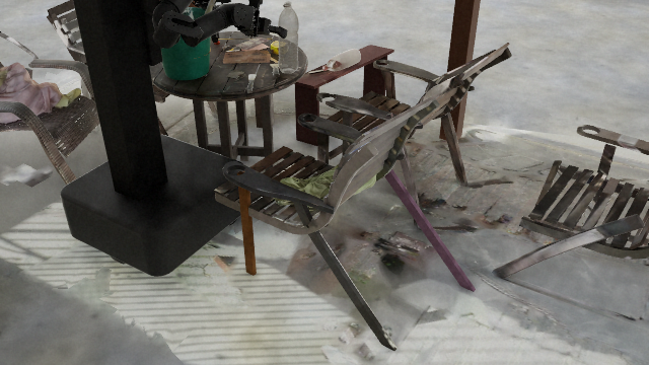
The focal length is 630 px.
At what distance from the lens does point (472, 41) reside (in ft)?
10.86

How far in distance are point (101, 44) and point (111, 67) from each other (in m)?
0.09

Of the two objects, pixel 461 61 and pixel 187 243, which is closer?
pixel 187 243

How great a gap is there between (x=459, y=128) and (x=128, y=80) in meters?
1.95

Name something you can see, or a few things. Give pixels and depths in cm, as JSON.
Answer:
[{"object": "clear plastic bottle", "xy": [289, 45], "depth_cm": 275.1}, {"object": "woven armchair", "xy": [55, 130], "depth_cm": 300.7}, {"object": "lounge chair", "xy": [380, 140], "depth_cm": 225.6}, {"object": "brown sandpaper sheet", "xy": [255, 55], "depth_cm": 299.1}]

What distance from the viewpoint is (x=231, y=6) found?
2216 millimetres

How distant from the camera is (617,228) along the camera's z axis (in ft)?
7.36

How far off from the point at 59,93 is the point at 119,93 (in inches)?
42.50

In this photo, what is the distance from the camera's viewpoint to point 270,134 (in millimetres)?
3158

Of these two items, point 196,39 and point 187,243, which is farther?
point 187,243

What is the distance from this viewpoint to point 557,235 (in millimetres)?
2422

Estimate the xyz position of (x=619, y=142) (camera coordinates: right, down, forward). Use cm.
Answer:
(119.3, -16.2, 256.4)

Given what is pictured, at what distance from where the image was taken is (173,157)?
9.476 feet

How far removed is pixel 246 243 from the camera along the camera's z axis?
2.62 metres

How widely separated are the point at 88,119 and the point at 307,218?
5.002 ft

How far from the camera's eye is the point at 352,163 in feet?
6.75

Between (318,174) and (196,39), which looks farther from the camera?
(318,174)

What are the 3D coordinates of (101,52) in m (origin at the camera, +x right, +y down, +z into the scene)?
(-0.796, -0.466, 2.263)
